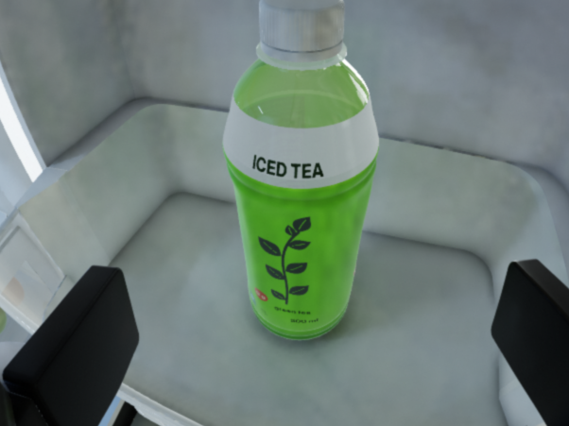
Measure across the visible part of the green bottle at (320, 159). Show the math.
Physical size ≈ 6.0 cm
Edges: (229, 176), (379, 149)
Size in the image = √((379 − 229)² + (176 − 149)²) = 152 px
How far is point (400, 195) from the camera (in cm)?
27.5
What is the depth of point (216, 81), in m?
0.256
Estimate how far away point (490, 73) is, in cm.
19.6
